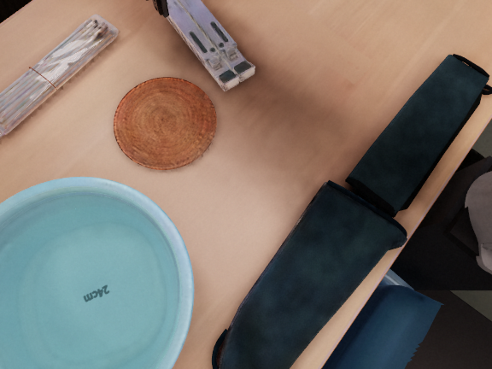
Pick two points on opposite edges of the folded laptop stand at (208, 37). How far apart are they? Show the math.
Physical size ≈ 6.3 cm
Edges: (192, 51), (222, 27)
Size in the image = √((222 - 192)² + (51 - 27)²) = 38 px
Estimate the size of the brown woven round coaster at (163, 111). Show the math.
Physical size ≈ 15.1 cm
Edges: (113, 123), (216, 123)
Size in the image = 216 - 113 = 103 px
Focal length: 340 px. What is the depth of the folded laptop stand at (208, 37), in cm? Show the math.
Depth = focal length × physical size / size in the image = 340 × 6.3 / 38 = 56.4 cm
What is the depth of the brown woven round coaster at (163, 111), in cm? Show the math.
Depth = focal length × physical size / size in the image = 340 × 15.1 / 103 = 49.8 cm
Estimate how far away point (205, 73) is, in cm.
53.4
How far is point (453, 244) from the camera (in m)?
0.502
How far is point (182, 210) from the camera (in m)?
0.467
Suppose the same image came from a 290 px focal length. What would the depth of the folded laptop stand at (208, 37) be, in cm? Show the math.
Depth = focal length × physical size / size in the image = 290 × 6.3 / 38 = 48.1 cm
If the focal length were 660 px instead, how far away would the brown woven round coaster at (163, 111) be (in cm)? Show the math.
Depth = focal length × physical size / size in the image = 660 × 15.1 / 103 = 96.8 cm
